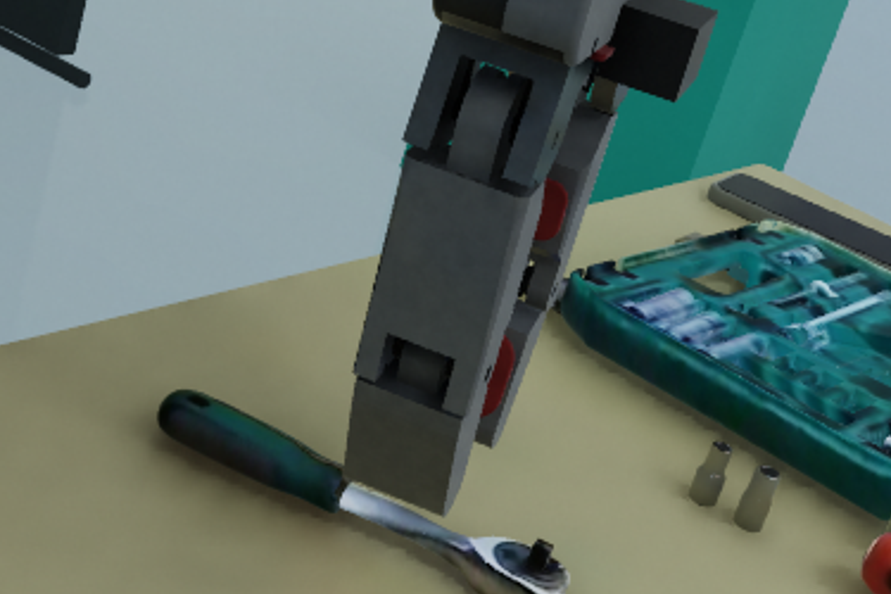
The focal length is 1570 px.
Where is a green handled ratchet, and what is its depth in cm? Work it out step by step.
Location: (276, 457)
Opposite edges: (157, 415), (565, 592)
Span in the image = √((565 - 157)² + (592 - 415)²) = 445 px
True span ≈ 15.2 cm
Depth = focal length · true span / span in the image = 1570 · 15.2 / 445 = 53.6 cm
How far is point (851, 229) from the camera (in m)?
1.007
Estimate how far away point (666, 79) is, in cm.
44.7
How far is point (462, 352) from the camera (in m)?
0.446
